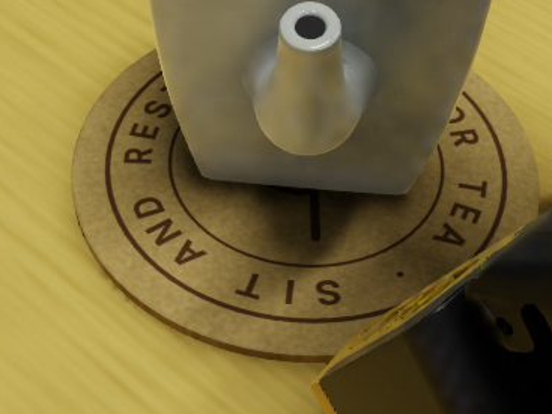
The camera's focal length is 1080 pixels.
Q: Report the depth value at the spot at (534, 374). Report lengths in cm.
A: ~13.1 cm.
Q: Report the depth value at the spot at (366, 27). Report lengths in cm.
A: ~18.2 cm.
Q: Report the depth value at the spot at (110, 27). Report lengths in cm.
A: ~26.6 cm.
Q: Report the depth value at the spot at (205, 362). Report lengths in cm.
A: ~20.3 cm.
